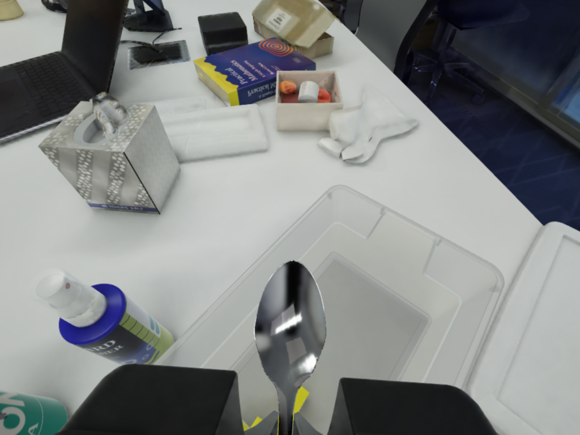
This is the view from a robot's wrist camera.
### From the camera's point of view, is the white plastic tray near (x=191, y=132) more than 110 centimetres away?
no

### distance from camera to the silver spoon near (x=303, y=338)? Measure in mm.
159 millimetres

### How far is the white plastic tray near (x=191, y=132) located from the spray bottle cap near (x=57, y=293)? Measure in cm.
44.4 centimetres

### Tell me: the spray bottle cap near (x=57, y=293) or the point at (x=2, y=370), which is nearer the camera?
the spray bottle cap near (x=57, y=293)

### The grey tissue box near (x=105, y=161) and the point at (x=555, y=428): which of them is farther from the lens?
the grey tissue box near (x=105, y=161)

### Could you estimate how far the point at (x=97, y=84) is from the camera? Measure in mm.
664 millimetres

